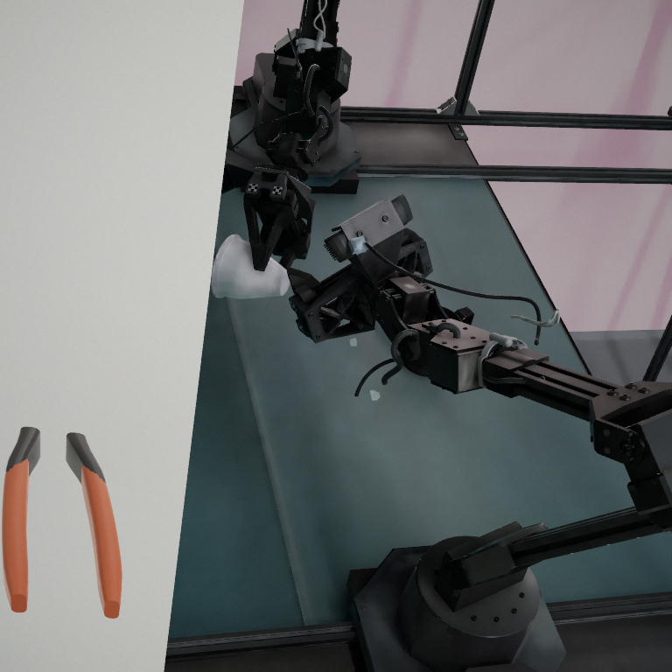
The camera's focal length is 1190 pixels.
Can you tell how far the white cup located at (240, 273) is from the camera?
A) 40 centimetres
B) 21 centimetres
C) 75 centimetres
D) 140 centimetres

D) 140 centimetres

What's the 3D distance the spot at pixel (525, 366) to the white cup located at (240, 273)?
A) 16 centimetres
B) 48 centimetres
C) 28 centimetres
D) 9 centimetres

B) 48 centimetres

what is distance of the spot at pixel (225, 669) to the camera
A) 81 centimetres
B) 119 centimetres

B) 119 centimetres

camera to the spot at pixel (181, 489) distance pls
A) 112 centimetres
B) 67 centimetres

B) 67 centimetres

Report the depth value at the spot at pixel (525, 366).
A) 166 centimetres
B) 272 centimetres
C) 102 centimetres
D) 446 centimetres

C) 102 centimetres

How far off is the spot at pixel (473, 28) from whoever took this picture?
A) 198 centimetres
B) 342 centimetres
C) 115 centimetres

A) 198 centimetres

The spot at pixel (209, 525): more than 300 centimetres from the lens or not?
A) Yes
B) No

B) No

